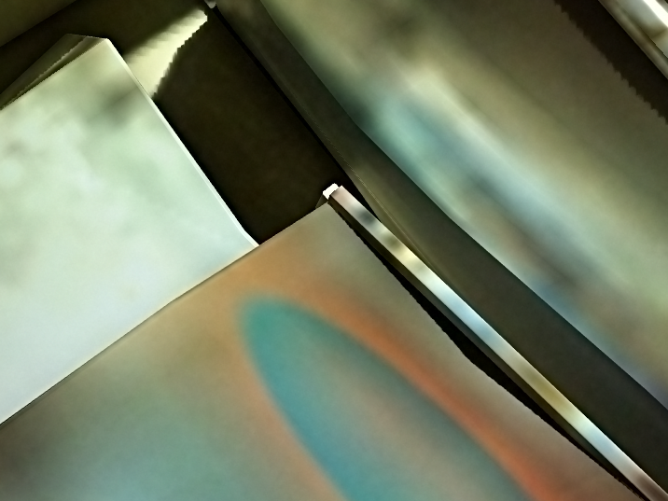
Figure out the depth difference between pixel (353,112) and the closer pixel (9,488)
[A] 4.5 inches
[B] 2.6 inches
[C] 0.9 inches
[D] 1.5 inches

B

How much farther away does pixel (462,206) sit than pixel (226,444)?
[A] 1.9 inches
[B] 3.3 inches

A

Estimate depth: pixel (346,87).
[A] 10.9 inches
[B] 20.6 inches

A

How far is pixel (413,173) from where the picture was taken?
[A] 10.7 inches
[B] 15.4 inches

A

Can you estimate how far pixel (346,87) is from pixel (576,160)?
[A] 0.7 inches
[B] 1.4 inches

B

Find the distance between pixel (226,444) and pixel (353,112).
[A] 5.8 inches
[B] 2.9 inches
[C] 8.3 inches
[D] 4.1 inches

B

Please report the distance between the lens and pixel (576,160).
[A] 10.6 inches
[B] 6.8 inches

A

